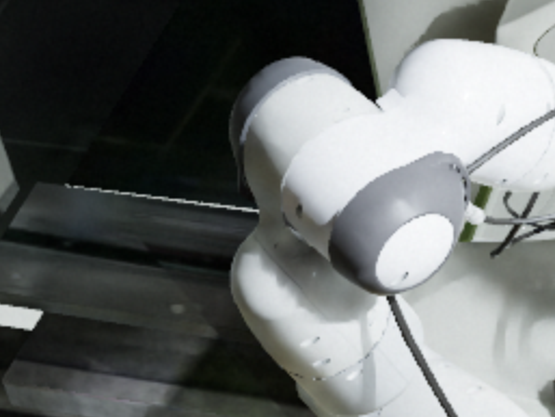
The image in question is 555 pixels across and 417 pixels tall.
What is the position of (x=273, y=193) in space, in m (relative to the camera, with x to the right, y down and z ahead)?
(-0.003, -0.011, 1.731)

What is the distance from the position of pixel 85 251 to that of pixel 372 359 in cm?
212.0

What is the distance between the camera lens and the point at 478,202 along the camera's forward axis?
2.540 m

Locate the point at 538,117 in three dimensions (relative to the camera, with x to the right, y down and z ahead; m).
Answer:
(0.201, -0.070, 1.746)

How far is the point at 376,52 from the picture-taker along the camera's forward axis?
3.172 metres

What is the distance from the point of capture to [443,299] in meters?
2.441

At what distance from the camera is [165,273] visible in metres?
3.814

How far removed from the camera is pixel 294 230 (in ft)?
5.754

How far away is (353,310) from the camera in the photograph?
177.0cm

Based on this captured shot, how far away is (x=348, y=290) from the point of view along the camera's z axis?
1763 millimetres

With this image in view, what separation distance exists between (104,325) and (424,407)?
6.299 ft

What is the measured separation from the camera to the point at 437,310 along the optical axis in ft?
7.974

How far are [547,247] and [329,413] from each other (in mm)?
617

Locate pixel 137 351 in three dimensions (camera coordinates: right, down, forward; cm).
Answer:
(-22.9, 23.3, 373.7)

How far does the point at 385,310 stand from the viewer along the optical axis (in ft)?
5.926

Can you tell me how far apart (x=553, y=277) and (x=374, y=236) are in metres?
0.816
